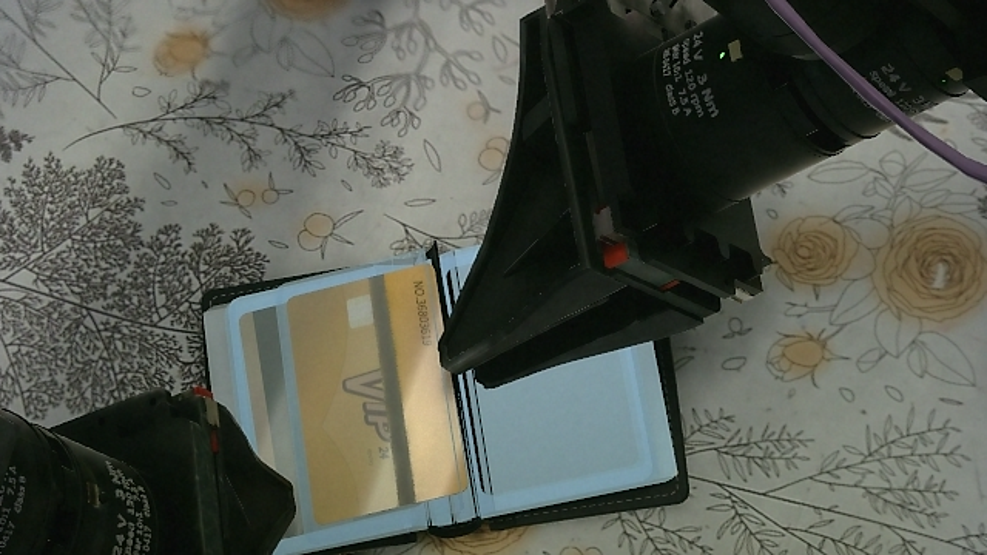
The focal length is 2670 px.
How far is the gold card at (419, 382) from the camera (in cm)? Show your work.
True size ~ 1.5 cm
Opposite edges: (399, 386), (442, 379)
Size in the image = sqrt((442 - 399)**2 + (386 - 379)**2) = 44 px
Depth = focal length * true size / size in the image = 2670 * 1.5 / 44 = 91.0 cm
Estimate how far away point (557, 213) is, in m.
0.88
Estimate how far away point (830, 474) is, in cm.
88.5
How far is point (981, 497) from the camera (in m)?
0.87
